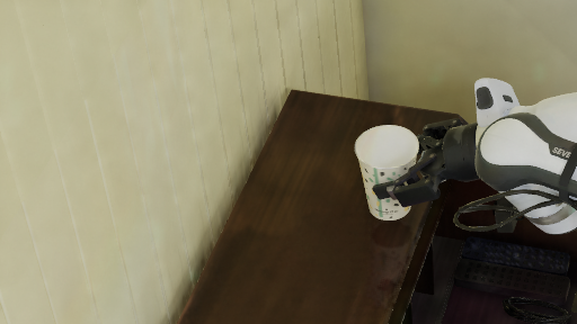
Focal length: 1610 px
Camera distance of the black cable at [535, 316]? ~2.42 meters.
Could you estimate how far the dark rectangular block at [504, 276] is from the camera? ~2.48 meters.
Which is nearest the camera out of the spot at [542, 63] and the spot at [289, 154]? The spot at [289, 154].
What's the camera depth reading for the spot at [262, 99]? ~2.43 meters.
